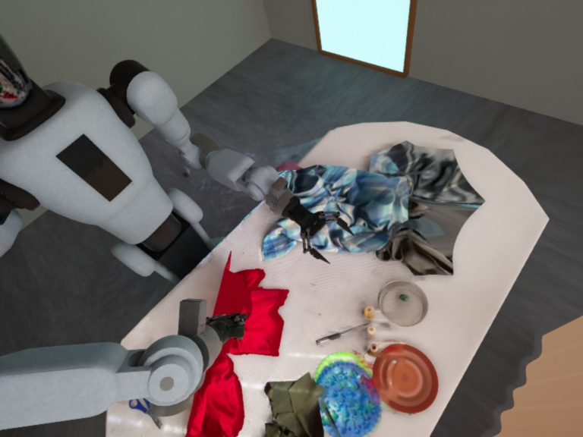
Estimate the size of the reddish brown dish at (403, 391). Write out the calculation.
Actual size ~ 14.4 cm
Edge pixels: (383, 400), (427, 357)
Size in the image = sqrt((427 - 383)**2 + (400 - 357)**2) = 62 px
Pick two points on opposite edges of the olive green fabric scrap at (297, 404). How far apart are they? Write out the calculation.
Actual size ~ 12.4 cm
Edge pixels: (269, 404), (319, 404)
Size in the image = 319 - 269 = 50 px
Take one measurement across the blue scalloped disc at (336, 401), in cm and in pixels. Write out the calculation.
Actual size ~ 12.2 cm
Edge pixels: (319, 405), (370, 396)
Size in the image = sqrt((370 - 319)**2 + (405 - 396)**2) = 52 px
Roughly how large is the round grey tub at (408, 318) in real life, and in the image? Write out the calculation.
Actual size ~ 12.3 cm
Edge pixels: (378, 303), (427, 303)
Size in the image = 427 - 378 = 49 px
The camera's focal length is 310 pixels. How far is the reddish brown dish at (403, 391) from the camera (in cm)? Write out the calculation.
Depth = focal length * actual size / size in the image = 310 * 14.4 / 62 = 72.0 cm
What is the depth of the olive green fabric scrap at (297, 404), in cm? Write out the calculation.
Depth = focal length * actual size / size in the image = 310 * 12.4 / 50 = 76.9 cm
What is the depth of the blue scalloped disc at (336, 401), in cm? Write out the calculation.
Depth = focal length * actual size / size in the image = 310 * 12.2 / 52 = 72.7 cm
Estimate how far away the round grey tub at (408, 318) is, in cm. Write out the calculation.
Depth = focal length * actual size / size in the image = 310 * 12.3 / 49 = 77.8 cm
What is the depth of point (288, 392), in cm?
77.0
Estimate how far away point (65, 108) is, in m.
0.623
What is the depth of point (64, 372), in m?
0.398
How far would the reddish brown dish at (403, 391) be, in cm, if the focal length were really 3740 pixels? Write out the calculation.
Depth = focal length * actual size / size in the image = 3740 * 14.4 / 62 = 868.6 cm
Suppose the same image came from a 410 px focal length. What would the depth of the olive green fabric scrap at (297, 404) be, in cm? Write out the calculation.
Depth = focal length * actual size / size in the image = 410 * 12.4 / 50 = 101.7 cm
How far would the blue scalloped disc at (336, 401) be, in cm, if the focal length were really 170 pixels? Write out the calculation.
Depth = focal length * actual size / size in the image = 170 * 12.2 / 52 = 39.9 cm
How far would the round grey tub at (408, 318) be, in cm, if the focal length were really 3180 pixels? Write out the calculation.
Depth = focal length * actual size / size in the image = 3180 * 12.3 / 49 = 798.2 cm
